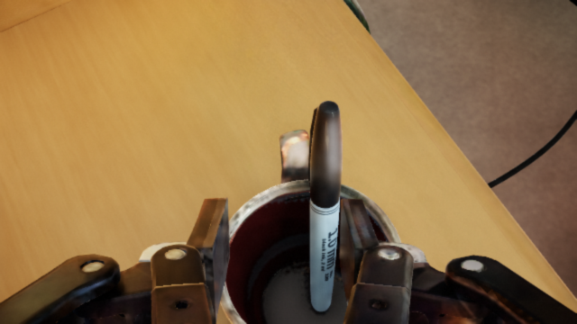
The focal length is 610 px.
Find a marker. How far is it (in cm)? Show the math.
Pixel: (326, 254)
Edge pixels: (310, 255), (336, 255)
Size in the image = 336 - 310 = 26 px
Real size ~ 1.2 cm
Distance from the camera = focal length * real size / size in the image = 610 * 1.2 / 26 = 28.2 cm
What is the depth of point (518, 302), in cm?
12.4
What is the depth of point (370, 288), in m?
0.12
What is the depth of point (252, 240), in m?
0.28
